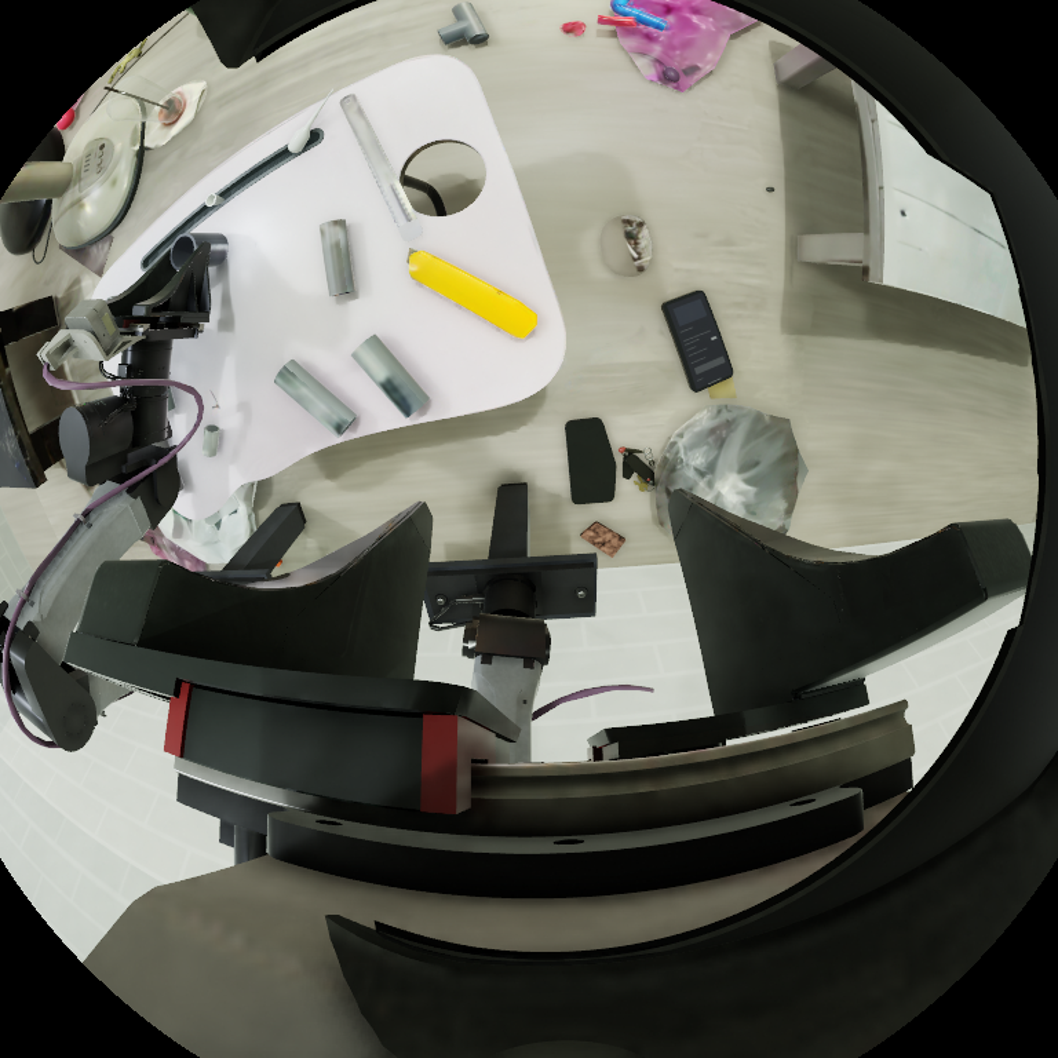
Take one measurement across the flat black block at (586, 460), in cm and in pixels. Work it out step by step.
True size ≈ 8.1 cm
Edges: (567, 462), (614, 458)
Size in the image = √((614 - 567)² + (462 - 458)²) = 47 px
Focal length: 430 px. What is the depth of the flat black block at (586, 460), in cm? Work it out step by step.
Depth = focal length × true size / size in the image = 430 × 8.1 / 47 = 74.1 cm
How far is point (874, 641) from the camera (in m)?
0.05
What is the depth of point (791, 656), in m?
0.07
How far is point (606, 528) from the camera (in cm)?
80.4
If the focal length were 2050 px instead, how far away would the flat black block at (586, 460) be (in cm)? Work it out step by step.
Depth = focal length × true size / size in the image = 2050 × 8.1 / 47 = 353.3 cm
